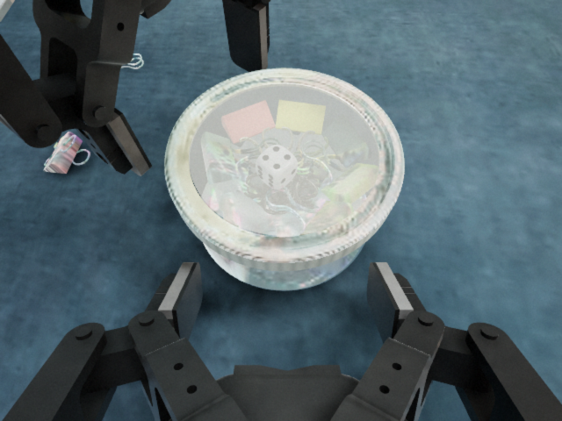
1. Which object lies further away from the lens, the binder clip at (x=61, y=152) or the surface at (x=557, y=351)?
The binder clip at (x=61, y=152)
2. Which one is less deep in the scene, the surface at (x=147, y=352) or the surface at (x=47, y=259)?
The surface at (x=147, y=352)
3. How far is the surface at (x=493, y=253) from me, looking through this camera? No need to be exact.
19 cm
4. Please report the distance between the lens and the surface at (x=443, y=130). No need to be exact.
23 cm
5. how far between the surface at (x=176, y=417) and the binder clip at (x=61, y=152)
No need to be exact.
19 cm
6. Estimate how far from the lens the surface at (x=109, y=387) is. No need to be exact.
11 cm
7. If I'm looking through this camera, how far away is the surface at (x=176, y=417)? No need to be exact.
8 cm
